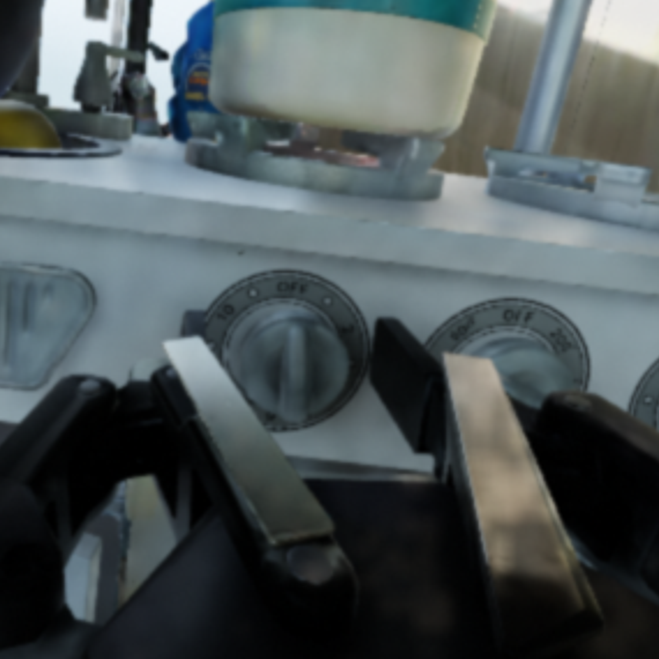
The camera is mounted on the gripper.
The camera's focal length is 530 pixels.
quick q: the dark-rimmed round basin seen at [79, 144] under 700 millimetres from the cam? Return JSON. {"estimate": true}
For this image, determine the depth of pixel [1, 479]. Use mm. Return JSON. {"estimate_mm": 80}
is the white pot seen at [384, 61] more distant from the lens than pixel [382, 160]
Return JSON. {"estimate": false}
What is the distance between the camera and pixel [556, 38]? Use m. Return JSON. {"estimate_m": 0.419}
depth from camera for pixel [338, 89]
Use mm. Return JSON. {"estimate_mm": 198}
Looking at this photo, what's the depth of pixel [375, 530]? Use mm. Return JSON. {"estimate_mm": 91}
